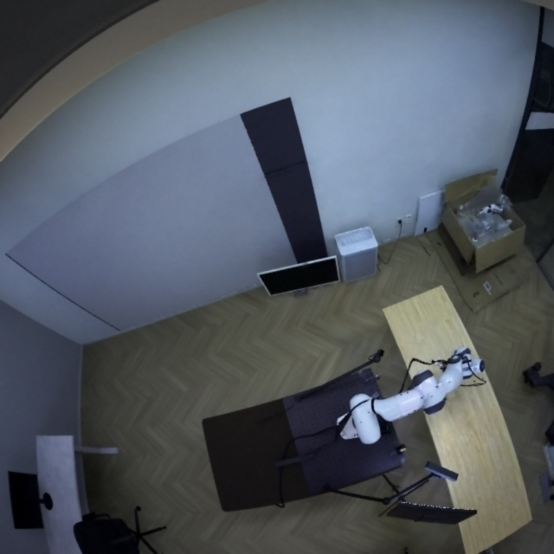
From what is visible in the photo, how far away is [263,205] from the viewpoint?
7.208 feet

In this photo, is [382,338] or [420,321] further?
[382,338]

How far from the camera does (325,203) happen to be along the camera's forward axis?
234.0 centimetres

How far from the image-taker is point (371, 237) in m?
2.477

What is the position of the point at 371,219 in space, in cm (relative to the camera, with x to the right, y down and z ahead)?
(91.7, -55.7, 262.4)

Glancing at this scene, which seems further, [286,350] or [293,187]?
[286,350]

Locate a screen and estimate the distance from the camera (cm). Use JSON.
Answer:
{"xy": [289, 275], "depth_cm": 259.3}

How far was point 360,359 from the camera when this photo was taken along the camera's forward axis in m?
2.449

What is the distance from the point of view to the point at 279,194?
7.006 feet

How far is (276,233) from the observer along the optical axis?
2.492 metres

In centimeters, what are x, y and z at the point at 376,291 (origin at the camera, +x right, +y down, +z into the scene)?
(99.3, 14.3, 274.5)

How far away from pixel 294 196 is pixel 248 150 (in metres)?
0.570

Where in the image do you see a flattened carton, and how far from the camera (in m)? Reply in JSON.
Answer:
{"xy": [481, 293], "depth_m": 2.374}

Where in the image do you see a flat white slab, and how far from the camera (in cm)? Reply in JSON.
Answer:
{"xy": [425, 212], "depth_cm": 262.6}

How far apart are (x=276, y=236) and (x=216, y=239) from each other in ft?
1.738

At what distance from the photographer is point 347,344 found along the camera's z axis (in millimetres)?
2554

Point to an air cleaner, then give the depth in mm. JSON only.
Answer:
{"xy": [355, 258], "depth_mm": 2521}

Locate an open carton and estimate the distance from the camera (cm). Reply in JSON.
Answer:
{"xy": [470, 202], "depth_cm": 227.9}

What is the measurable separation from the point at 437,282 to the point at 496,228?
2.754 feet

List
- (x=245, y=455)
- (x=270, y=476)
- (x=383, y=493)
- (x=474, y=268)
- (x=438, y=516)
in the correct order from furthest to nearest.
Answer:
(x=474, y=268)
(x=383, y=493)
(x=245, y=455)
(x=270, y=476)
(x=438, y=516)

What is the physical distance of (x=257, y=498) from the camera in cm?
141.2

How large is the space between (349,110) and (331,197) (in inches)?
31.12
